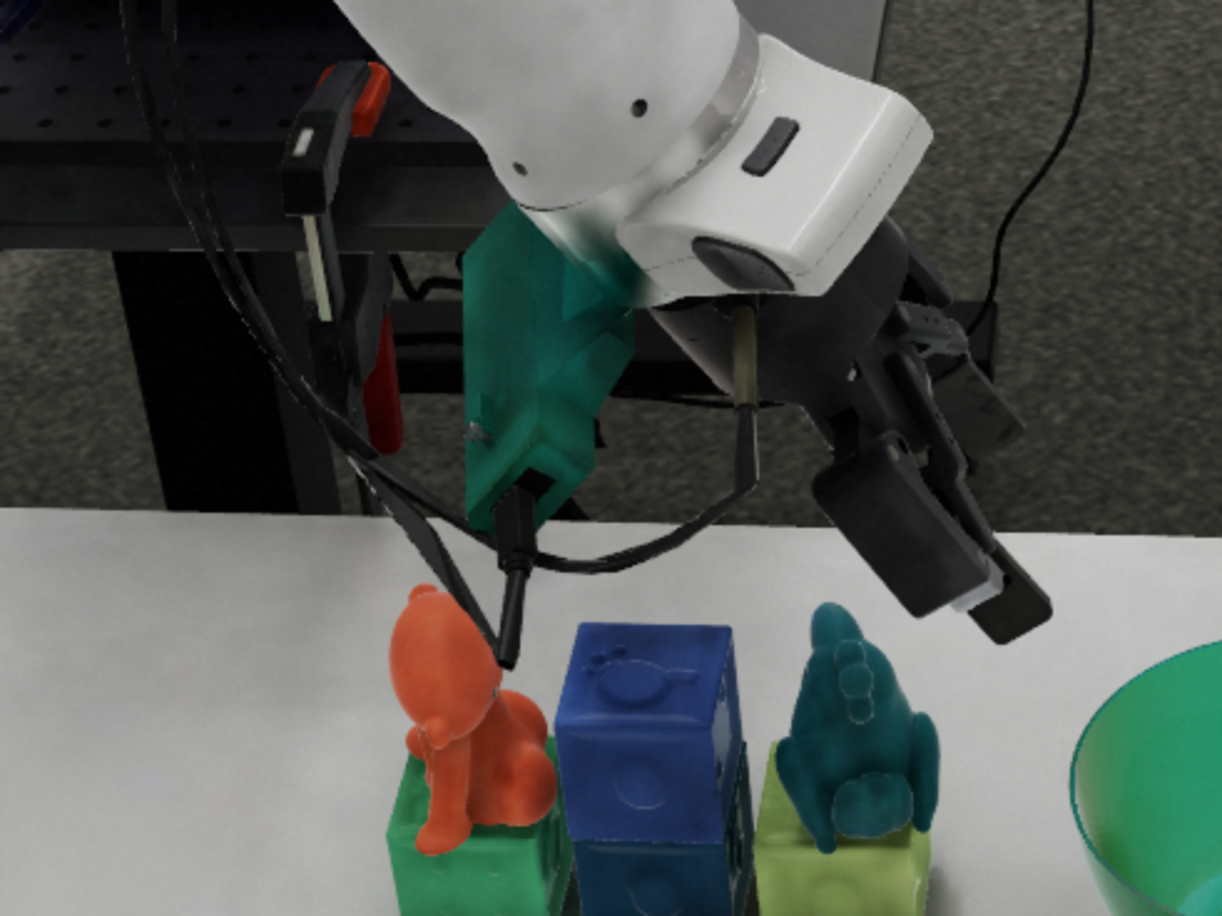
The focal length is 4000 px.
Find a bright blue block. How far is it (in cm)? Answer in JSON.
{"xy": [645, 725], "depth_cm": 134.0}
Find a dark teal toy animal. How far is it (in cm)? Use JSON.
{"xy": [847, 710], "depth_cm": 134.0}
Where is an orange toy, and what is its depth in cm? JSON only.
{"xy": [471, 782], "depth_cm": 137.6}
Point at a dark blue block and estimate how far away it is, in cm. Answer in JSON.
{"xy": [618, 879], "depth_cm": 138.8}
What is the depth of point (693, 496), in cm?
263.6
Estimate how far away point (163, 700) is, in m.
1.534
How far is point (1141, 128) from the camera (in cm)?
295.4
